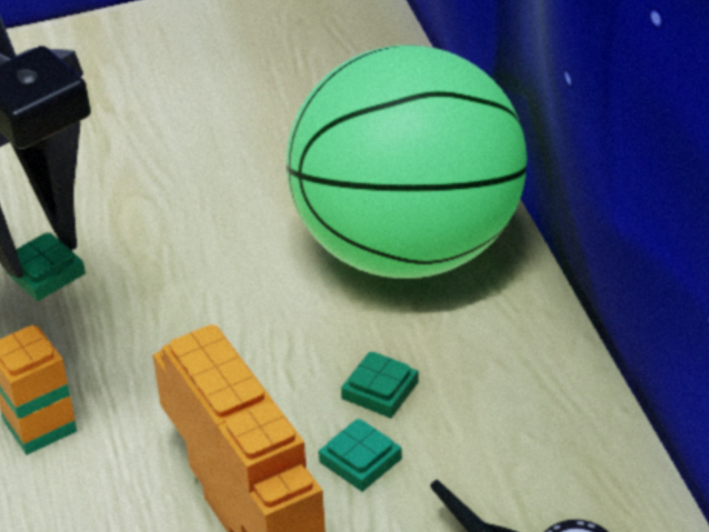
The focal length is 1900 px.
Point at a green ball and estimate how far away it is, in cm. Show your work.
Position in the image: (368, 165)
Edges: (286, 161), (525, 161)
Apparent size = 525 - 286 = 239 px
Real size ≈ 13.4 cm
Distance from the camera = focal length × real size / apparent size = 1900 × 13.4 / 239 = 106.5 cm
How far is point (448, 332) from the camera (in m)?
1.09
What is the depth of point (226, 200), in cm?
119.5
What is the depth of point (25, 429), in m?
1.04
